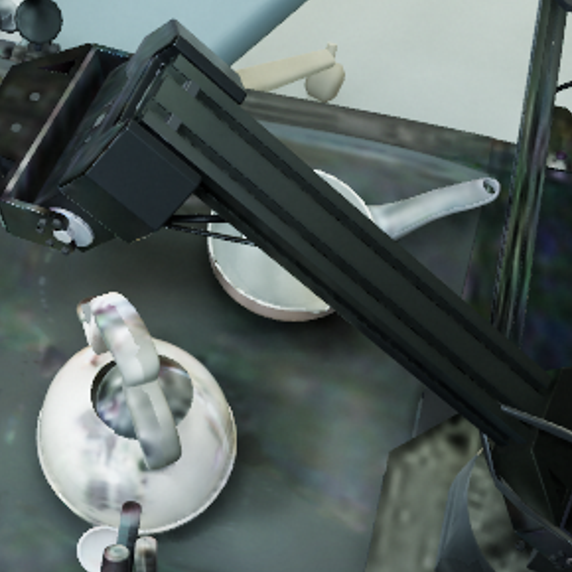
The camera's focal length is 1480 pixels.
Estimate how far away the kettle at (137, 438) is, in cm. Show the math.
Physical span ~ 12.4 cm
Edges: (59, 371), (212, 502)
Span in the image = sqrt((212 - 59)**2 + (502 - 371)**2) = 201 px
Distance from the camera = focal length * physical span / span in the image = 1480 * 12.4 / 201 = 91.3 cm
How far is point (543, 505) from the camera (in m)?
0.722
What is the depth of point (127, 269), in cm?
101.0
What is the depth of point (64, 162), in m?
0.690
